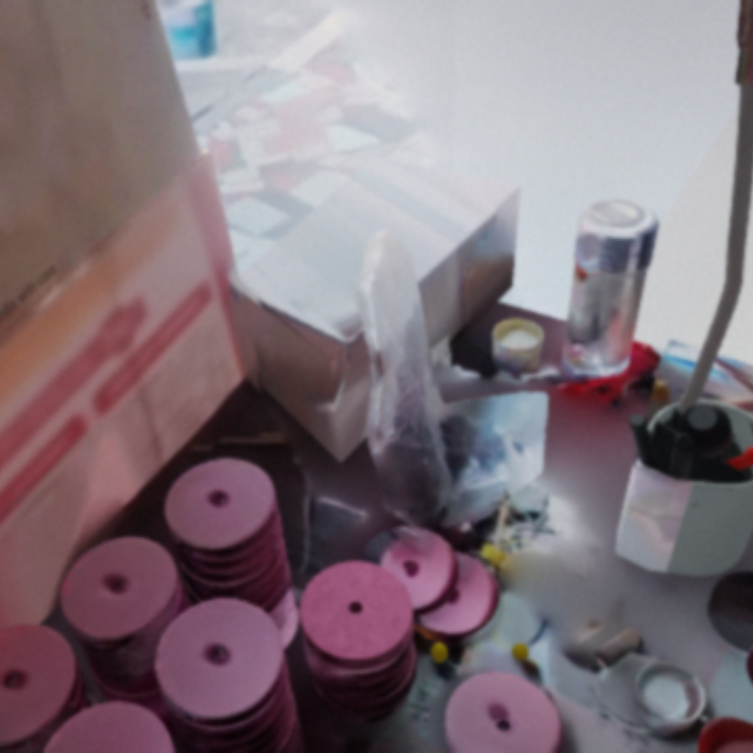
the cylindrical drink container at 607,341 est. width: 7 cm.
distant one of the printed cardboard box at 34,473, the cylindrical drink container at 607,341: The cylindrical drink container.
